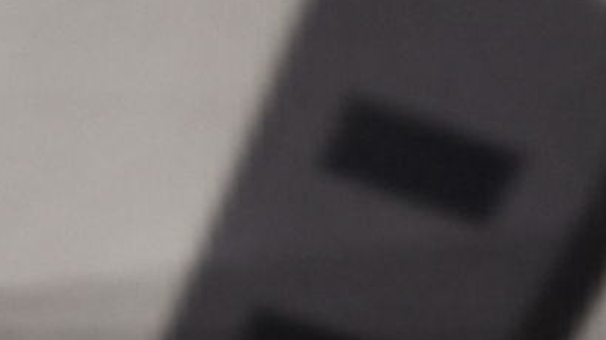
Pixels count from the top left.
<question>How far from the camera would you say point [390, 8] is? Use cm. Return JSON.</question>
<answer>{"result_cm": 5.2}</answer>
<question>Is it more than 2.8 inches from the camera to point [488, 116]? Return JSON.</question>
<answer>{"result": false}</answer>
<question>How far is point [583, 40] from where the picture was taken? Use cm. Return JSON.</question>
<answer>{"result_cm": 5.2}</answer>
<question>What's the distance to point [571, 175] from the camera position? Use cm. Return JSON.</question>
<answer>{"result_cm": 5.5}</answer>
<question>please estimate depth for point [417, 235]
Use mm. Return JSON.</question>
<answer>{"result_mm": 56}</answer>
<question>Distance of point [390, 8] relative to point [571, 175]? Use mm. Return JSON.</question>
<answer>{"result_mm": 10}</answer>
